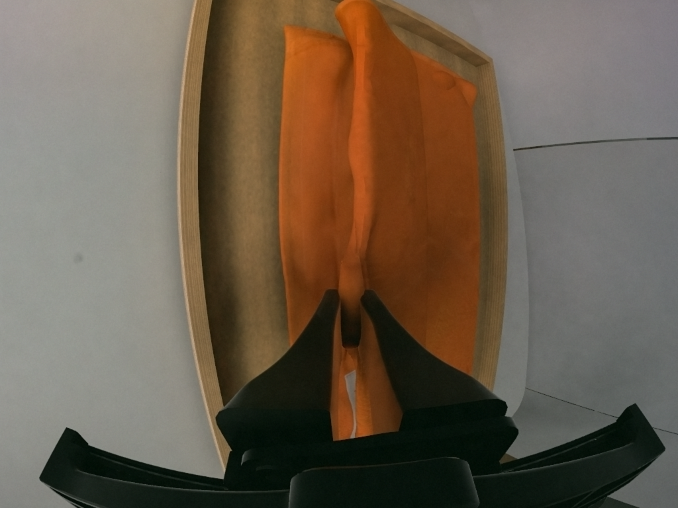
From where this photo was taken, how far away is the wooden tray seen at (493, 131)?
25.8 cm.

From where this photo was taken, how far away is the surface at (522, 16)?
23.6 cm.

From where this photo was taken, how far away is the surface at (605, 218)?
26.1 cm.

